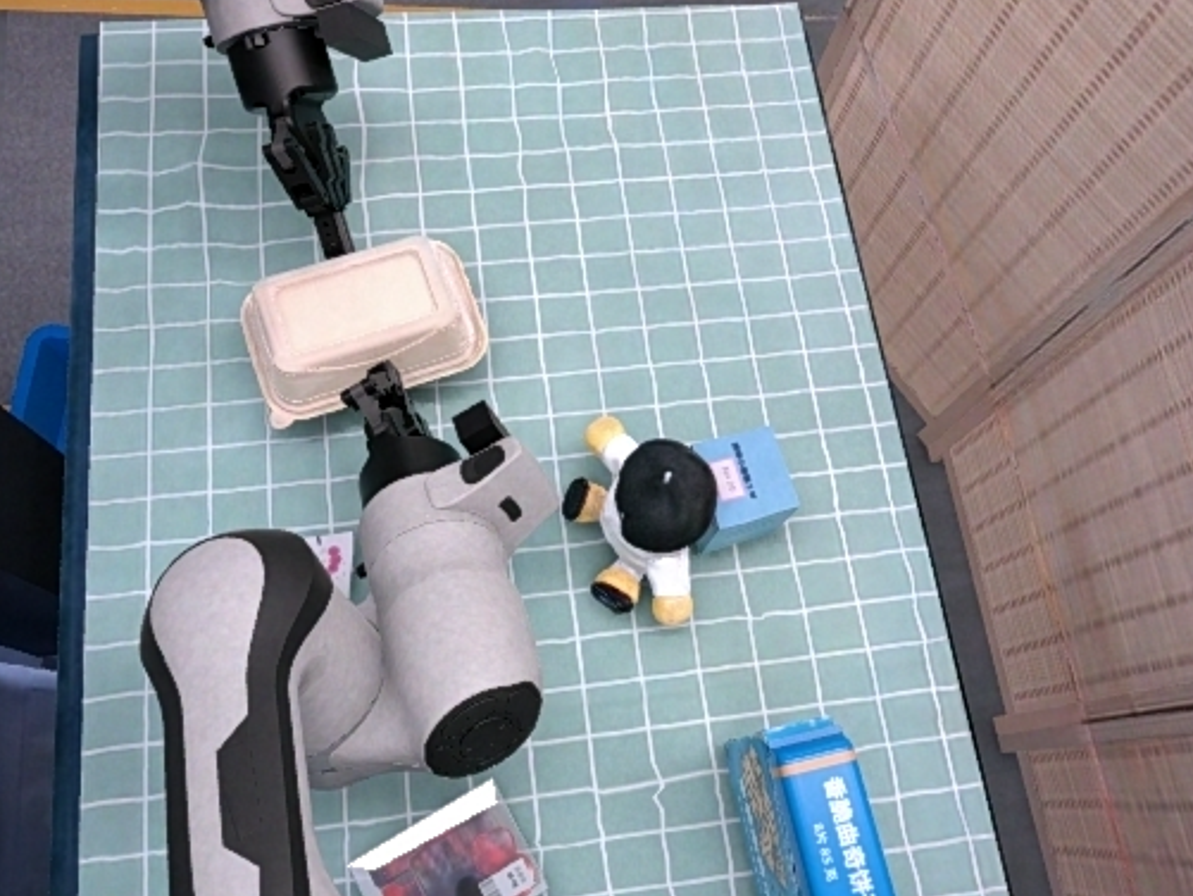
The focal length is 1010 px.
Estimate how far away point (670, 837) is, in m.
0.787
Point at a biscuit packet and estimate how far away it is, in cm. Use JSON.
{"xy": [846, 861], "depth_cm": 63.1}
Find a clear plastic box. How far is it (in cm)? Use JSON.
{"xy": [456, 880], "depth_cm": 68.8}
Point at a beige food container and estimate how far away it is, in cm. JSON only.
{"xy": [308, 353], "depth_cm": 77.1}
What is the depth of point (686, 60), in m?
1.030
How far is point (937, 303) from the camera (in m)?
1.525
